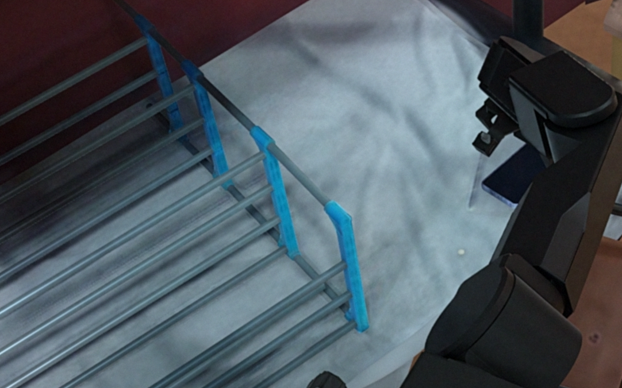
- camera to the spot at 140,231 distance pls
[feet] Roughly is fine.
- Roughly 5 feet.
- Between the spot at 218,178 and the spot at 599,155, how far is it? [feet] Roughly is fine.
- Roughly 2 feet.
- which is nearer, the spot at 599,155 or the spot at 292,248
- The spot at 599,155.
